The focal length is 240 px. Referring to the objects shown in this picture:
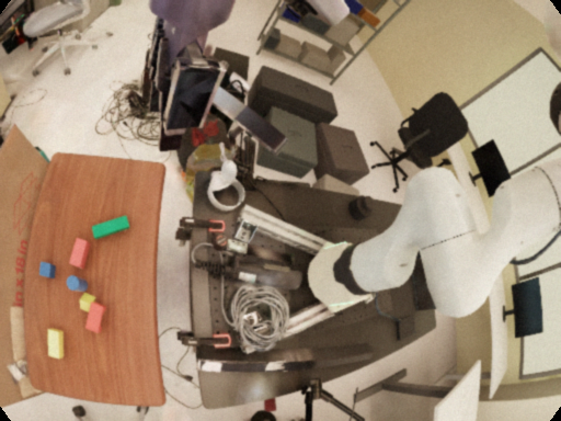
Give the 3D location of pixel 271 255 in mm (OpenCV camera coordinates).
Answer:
(-23, 114, 582)

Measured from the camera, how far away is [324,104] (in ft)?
5.839

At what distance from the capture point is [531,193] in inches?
7.56

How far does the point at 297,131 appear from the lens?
5.235 ft

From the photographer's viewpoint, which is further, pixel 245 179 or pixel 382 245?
pixel 245 179

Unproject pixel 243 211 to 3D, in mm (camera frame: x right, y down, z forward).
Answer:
(-90, 1, 570)

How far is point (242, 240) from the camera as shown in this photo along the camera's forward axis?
0.562m

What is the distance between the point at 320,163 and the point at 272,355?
152.3 cm

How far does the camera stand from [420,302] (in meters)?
0.777

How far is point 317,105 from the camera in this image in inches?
68.08

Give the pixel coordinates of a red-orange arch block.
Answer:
[92, 320]

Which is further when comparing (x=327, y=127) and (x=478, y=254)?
(x=327, y=127)

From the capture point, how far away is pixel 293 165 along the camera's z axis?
1617 millimetres

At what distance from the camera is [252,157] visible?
0.654m

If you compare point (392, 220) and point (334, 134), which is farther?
point (334, 134)

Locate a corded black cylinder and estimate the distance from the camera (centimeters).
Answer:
[287,275], 55.1 centimeters

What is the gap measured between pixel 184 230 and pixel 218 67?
488 millimetres

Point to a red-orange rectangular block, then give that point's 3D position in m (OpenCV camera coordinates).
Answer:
(79, 255), at (-0.423, 0.096, 0.362)

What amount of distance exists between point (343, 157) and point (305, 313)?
1.427 metres

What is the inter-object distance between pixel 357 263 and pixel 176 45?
1.452ft

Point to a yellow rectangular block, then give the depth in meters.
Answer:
[58, 338], 0.274 meters
